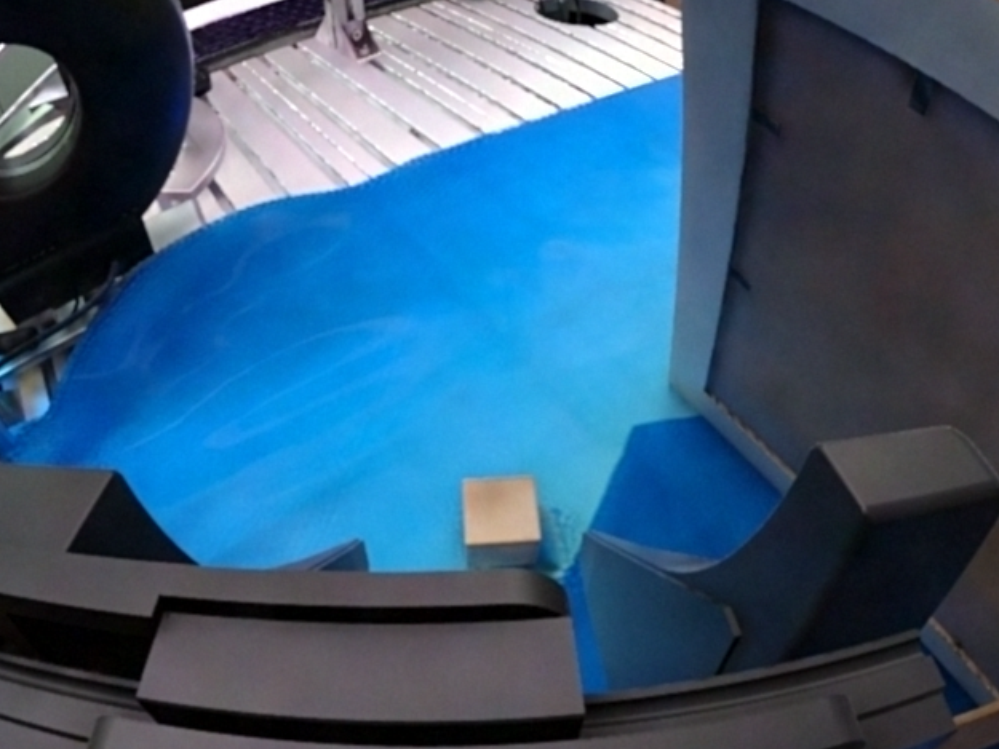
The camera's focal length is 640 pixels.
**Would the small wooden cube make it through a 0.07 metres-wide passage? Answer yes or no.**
Yes.

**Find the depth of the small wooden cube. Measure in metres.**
0.243 metres.

